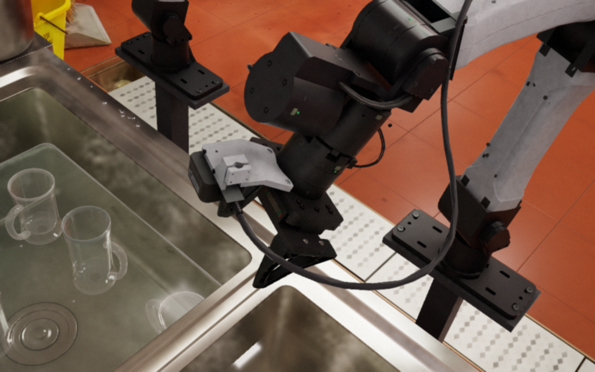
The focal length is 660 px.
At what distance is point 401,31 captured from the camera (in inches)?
20.48

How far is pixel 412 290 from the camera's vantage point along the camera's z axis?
190.7cm

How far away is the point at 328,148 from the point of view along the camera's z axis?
22.39 inches

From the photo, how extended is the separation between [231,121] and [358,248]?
69.4 cm

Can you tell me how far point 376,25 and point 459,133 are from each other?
2.008m

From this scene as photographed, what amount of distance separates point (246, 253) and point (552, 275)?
1.408 m

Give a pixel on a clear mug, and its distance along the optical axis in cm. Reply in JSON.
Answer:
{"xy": [99, 214], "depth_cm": 106.0}

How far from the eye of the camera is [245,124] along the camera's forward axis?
2.359 m

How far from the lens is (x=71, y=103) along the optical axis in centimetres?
107.3

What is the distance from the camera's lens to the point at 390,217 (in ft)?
6.927

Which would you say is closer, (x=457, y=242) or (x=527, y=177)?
(x=527, y=177)

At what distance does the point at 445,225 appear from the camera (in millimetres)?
2115

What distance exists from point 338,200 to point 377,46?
63.44 inches

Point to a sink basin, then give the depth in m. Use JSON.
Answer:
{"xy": [328, 343], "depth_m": 0.874}

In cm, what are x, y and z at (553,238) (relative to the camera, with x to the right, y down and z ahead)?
(82.3, 16.9, 212.8)

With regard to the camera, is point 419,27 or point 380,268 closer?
point 419,27

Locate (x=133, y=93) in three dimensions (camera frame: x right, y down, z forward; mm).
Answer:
(-595, -337, 2408)

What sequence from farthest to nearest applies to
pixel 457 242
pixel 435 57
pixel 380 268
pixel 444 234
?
pixel 380 268
pixel 444 234
pixel 457 242
pixel 435 57

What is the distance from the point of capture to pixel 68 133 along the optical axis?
1112 mm
